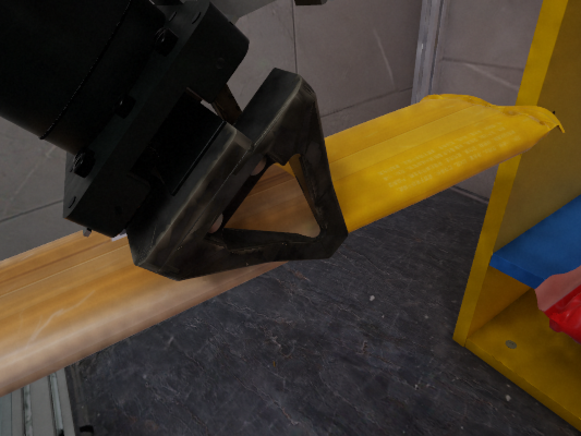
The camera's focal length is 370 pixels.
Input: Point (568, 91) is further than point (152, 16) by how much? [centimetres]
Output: 20.6
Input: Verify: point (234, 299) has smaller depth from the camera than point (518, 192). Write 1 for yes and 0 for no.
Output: 0
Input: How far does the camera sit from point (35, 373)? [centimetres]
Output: 11.4
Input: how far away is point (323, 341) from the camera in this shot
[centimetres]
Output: 46.8
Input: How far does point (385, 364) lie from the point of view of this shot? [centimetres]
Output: 43.7
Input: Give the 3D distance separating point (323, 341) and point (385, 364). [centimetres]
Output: 7.7
